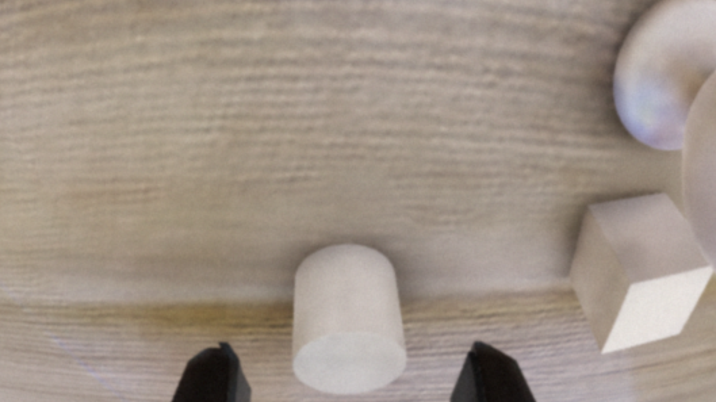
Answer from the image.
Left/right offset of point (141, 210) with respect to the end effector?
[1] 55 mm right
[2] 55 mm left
[2] 55 mm left

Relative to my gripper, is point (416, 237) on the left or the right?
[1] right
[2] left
[1] right

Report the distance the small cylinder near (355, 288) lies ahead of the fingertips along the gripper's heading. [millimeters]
15 mm

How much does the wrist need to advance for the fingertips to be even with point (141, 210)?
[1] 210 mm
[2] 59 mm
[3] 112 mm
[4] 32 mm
[4] 32 mm

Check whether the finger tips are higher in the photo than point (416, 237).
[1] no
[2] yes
[1] no

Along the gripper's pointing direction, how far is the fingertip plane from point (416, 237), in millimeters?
31 mm

